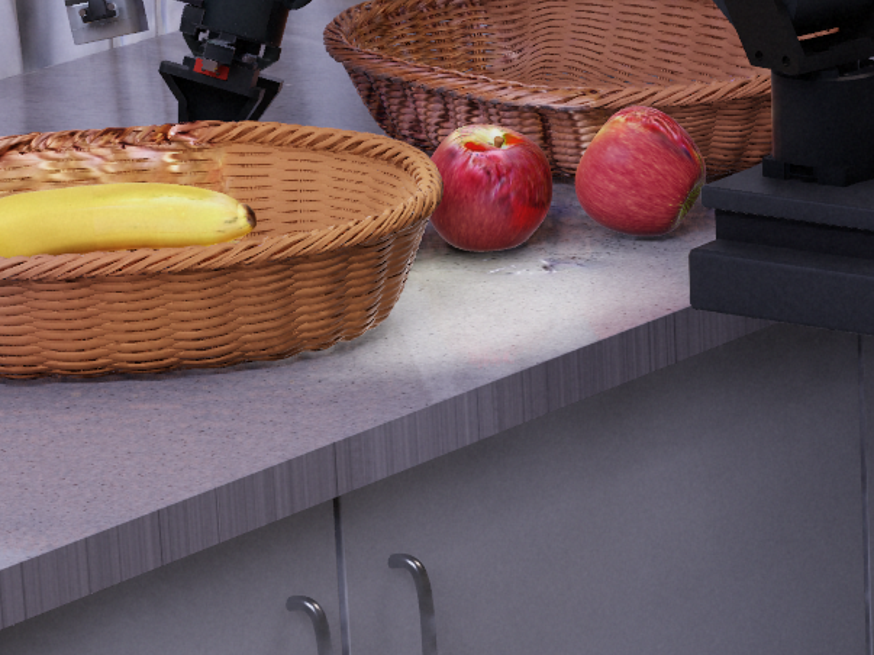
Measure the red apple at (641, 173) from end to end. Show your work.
Actual size ≈ 7.5 cm
Edges: (606, 227), (676, 121)
Size in the image = sqrt((676 - 606)^2 + (227 - 121)^2) = 127 px
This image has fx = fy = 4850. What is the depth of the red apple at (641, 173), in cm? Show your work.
Depth = focal length * actual size / size in the image = 4850 * 7.5 / 127 = 286.4 cm
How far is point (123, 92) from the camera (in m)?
3.277
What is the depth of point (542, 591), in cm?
271.0
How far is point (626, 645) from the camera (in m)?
2.780
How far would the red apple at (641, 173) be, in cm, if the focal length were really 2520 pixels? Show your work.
Depth = focal length * actual size / size in the image = 2520 * 7.5 / 127 = 148.8 cm
